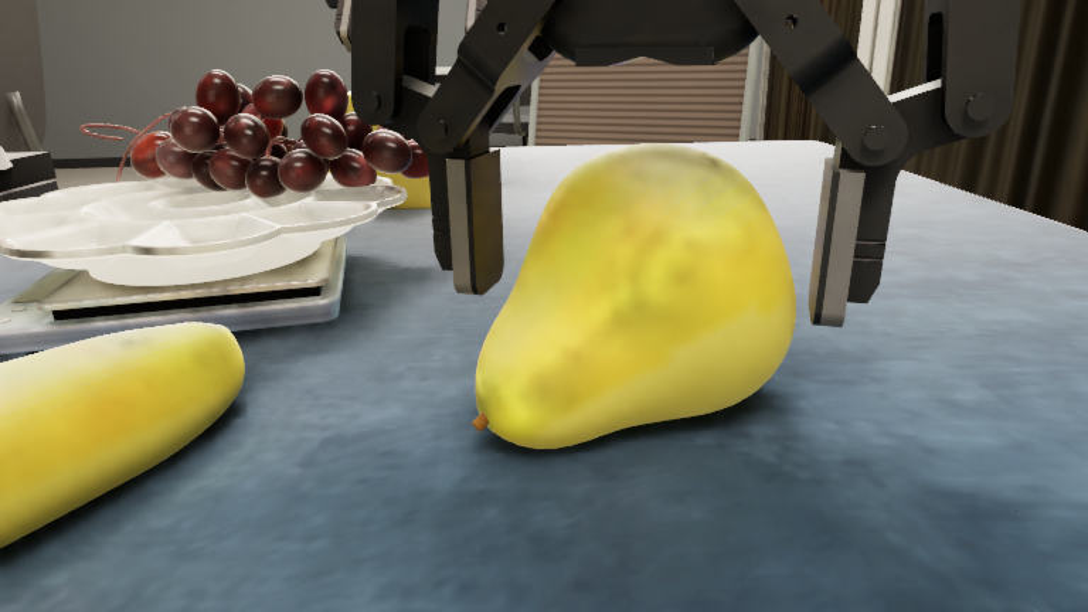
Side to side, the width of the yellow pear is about 0.072m.
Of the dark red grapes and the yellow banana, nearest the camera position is the yellow banana.
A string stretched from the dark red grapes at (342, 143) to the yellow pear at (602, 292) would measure 0.179m.
